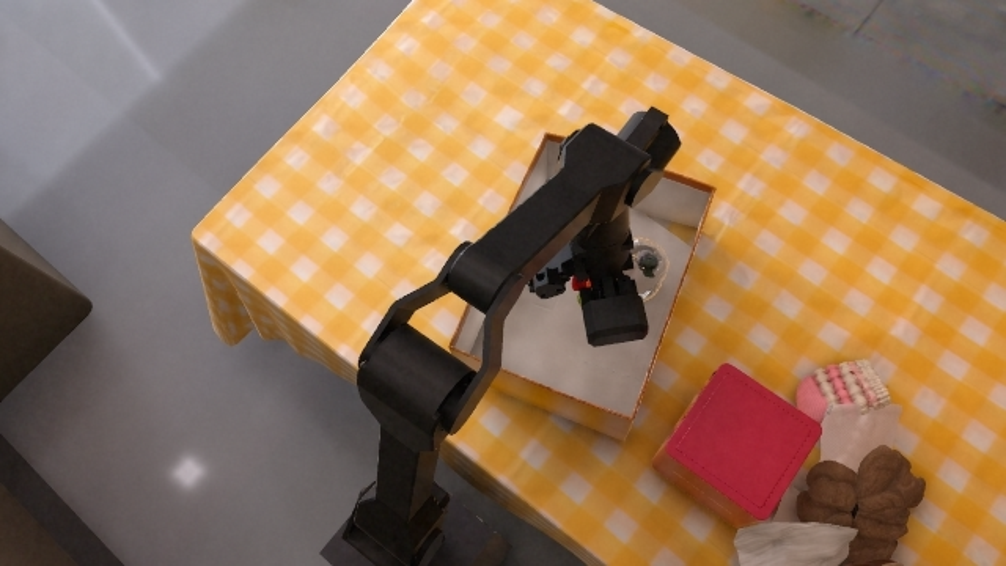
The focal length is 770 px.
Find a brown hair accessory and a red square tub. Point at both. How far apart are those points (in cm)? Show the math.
Brown hair accessory: pixel (882, 469), depth: about 78.3 cm
Red square tub: pixel (701, 492), depth: about 80.1 cm
Difference across the image: about 18.2 cm
Depth difference = 80.1 - 78.3 = 1.8 cm
Total distance = sqrt(difference across the image^2 + depth difference^2) = sqrt(18.2^2 + 1.8^2) = 18.3 cm
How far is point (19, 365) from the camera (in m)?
1.343
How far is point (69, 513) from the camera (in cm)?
128.0
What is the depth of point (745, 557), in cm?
78.2
